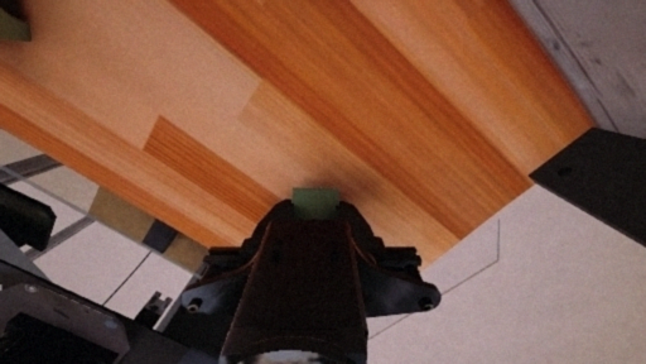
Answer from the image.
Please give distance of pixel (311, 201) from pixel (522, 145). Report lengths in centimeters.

13.8

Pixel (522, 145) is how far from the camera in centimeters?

15.2

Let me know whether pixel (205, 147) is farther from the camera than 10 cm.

yes

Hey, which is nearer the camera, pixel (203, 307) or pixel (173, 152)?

pixel (203, 307)

